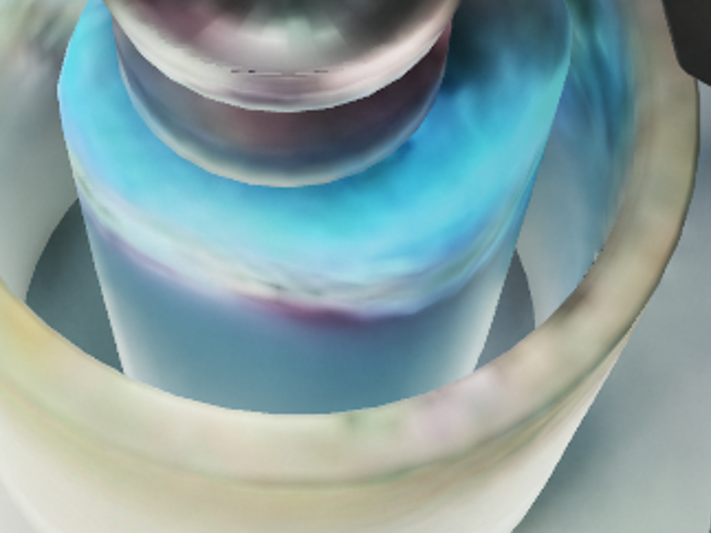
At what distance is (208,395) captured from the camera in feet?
0.746

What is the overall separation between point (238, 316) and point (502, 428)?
0.040 m

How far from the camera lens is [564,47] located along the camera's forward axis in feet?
0.621

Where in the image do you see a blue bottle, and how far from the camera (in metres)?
(364, 51), 0.156 metres

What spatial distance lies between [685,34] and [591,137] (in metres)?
0.042

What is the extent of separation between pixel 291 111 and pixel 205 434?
1.37 inches

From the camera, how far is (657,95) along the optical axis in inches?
7.45

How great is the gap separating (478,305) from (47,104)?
7.1 centimetres

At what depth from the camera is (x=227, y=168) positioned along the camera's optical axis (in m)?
0.169

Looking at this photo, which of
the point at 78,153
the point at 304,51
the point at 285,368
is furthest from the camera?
the point at 285,368

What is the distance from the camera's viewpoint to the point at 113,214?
0.628ft

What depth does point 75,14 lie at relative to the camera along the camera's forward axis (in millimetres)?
230

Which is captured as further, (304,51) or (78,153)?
(78,153)

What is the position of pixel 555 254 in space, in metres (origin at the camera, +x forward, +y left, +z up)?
(0.244, -0.029, 0.002)

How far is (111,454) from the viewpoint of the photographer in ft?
0.573

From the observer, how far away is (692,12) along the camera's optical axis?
0.171 meters

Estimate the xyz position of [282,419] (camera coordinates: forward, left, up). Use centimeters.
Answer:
(17.2, 0.7, -1.5)

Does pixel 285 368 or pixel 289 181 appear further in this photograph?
pixel 285 368
